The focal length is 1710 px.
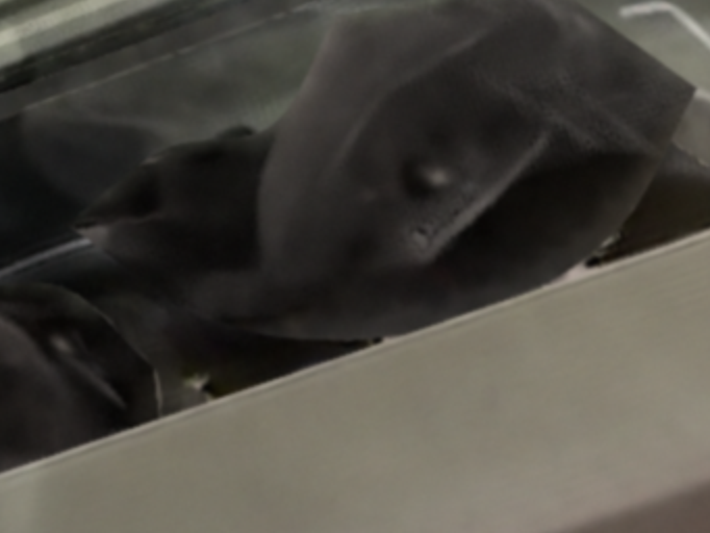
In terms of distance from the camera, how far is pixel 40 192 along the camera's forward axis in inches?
21.59

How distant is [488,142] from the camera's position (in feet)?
1.218

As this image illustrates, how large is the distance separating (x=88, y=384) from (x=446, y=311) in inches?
3.82

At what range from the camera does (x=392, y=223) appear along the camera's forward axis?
1.216 ft

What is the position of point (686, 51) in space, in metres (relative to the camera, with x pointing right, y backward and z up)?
(0.248, -1.316, 0.162)

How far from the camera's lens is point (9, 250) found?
555 millimetres

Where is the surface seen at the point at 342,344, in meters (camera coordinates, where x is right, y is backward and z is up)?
(-0.004, -0.577, -0.026)

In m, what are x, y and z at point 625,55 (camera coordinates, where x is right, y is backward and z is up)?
(0.062, -0.402, 0.049)

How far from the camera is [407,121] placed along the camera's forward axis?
0.369 meters

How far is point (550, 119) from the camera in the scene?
0.383 metres

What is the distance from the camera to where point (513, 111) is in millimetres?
378

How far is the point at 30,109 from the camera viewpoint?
539mm

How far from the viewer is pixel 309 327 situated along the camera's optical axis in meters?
0.425
